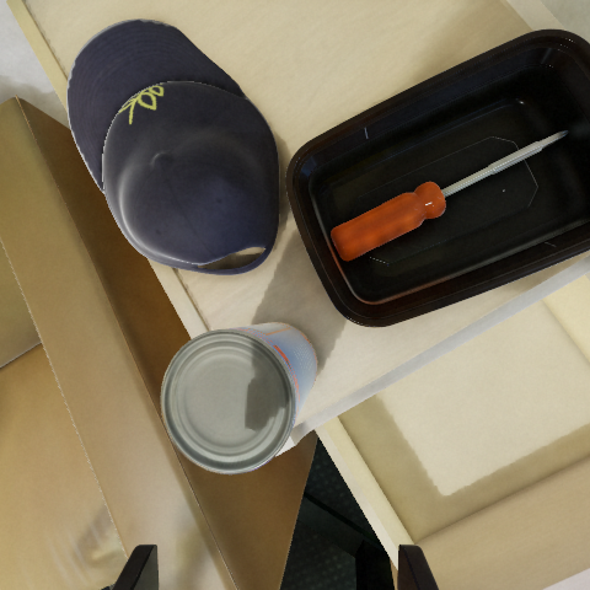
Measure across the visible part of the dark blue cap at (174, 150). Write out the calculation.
Actual size ≈ 16.6 cm
Edge pixels: (100, 190), (256, 107)
Size in the image = √((256 - 100)² + (190 - 107)²) = 177 px
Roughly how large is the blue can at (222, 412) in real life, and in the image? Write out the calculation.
Actual size ≈ 8.8 cm
Edge pixels: (198, 465), (265, 323)
Size in the image = √((265 - 198)² + (465 - 323)²) = 157 px
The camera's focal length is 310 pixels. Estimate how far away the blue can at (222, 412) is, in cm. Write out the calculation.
Depth = focal length × actual size / size in the image = 310 × 8.8 / 157 = 17.4 cm
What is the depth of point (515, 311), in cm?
27.9
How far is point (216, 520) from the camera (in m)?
0.328
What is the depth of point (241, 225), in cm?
22.2
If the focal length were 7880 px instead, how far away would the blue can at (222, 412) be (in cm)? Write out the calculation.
Depth = focal length × actual size / size in the image = 7880 × 8.8 / 157 = 441.7 cm
